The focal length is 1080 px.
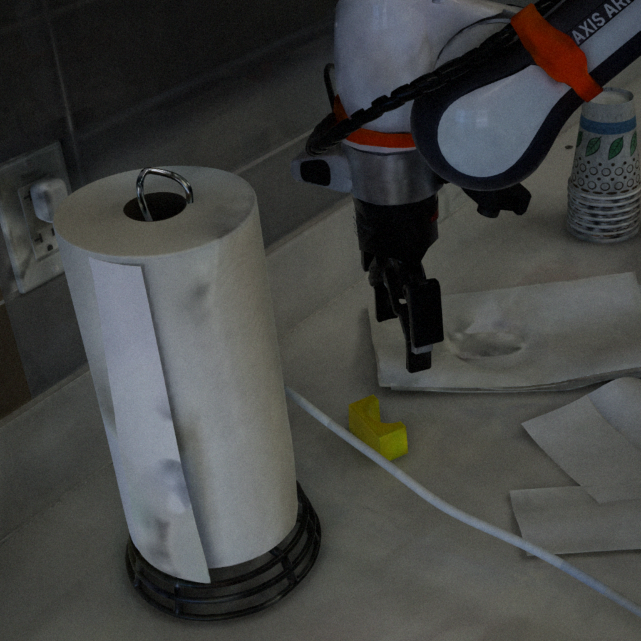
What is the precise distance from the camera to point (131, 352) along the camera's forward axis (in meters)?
0.722

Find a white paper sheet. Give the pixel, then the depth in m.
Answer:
(597,434), 1.006 m

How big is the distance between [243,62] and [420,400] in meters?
0.376

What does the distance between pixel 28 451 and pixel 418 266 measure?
0.380 metres

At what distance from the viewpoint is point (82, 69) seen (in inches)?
35.14

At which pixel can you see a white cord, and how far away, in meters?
(512, 538), 0.799 meters

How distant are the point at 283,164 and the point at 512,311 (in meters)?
0.299

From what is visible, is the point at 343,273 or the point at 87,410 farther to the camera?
the point at 343,273

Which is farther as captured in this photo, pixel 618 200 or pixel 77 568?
pixel 618 200

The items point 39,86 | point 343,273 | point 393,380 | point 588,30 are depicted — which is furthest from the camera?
point 343,273

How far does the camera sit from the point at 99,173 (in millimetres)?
938

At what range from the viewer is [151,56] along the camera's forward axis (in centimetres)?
94.7

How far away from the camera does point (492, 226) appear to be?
4.505ft

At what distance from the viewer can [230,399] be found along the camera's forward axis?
755 mm

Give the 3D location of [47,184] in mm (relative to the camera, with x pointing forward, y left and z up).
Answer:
(866, 220, 110)

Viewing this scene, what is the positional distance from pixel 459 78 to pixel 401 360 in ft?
1.360

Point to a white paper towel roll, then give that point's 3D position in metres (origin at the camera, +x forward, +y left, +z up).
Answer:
(143, 338), at (0.712, 0.117, -0.012)

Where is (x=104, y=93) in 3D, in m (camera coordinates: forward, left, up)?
(0.917, 0.185, 0.194)

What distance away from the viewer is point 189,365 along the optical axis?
0.729 meters

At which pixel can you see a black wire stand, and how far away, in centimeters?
(310, 530), 89.9 centimeters

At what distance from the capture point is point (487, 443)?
1012mm
